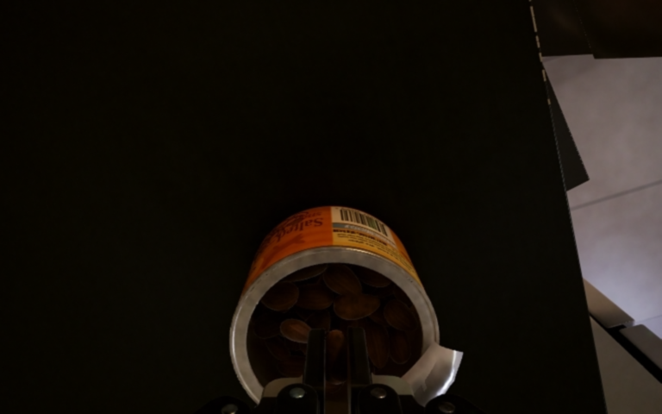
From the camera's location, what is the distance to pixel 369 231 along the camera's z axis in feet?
0.703

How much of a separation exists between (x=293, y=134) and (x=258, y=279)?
0.256ft

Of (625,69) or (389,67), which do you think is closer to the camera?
(389,67)

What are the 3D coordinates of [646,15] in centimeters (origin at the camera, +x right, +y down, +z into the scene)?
(27.7, -16.9, 42.9)

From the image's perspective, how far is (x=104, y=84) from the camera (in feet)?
0.742

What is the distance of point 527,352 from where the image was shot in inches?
10.61

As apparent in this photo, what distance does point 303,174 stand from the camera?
240mm

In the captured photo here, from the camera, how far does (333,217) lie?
0.734 feet

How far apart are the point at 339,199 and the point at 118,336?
0.140m

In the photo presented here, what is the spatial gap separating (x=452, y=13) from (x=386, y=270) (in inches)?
4.77

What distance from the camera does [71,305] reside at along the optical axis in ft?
0.840

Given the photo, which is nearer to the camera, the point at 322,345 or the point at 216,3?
the point at 322,345

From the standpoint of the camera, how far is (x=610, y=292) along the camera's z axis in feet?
3.525

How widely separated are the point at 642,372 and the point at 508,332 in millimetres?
611

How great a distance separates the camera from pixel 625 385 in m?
0.710

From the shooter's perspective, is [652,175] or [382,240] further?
[652,175]

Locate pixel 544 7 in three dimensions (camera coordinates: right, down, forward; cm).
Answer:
(26.3, -24.6, 60.3)
